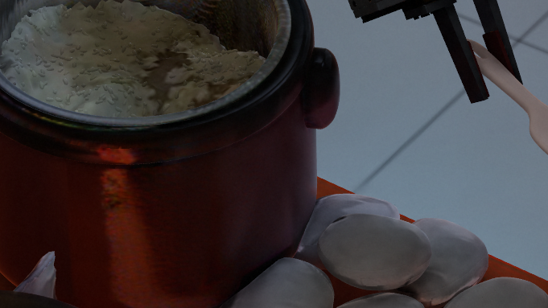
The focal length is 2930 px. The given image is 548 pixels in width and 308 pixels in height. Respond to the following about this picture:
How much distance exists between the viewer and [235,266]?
7.219ft

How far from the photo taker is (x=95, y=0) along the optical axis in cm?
230.5

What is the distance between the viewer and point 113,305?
2.198 meters

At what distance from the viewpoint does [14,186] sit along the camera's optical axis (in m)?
2.163

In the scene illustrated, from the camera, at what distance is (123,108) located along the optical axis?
2.201 meters

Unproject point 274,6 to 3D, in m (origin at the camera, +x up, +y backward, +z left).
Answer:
(0.112, -2.213, 0.000)

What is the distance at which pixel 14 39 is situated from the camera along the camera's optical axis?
2.233 metres

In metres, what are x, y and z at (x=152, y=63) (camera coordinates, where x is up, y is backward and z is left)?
(0.069, -2.246, 0.093)

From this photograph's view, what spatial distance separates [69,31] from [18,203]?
0.573 feet

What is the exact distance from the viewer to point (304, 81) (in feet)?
7.129

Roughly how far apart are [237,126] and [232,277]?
14.1 cm

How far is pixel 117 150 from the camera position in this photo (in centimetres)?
210.2

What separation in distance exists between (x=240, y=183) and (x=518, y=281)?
0.763ft

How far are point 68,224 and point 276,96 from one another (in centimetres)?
18.0

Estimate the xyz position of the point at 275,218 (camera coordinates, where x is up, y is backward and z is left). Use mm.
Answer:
(-48, -2205, -1)

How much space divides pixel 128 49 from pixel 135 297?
20.1 cm

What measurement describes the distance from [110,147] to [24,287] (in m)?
0.126

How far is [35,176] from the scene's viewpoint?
214.2cm
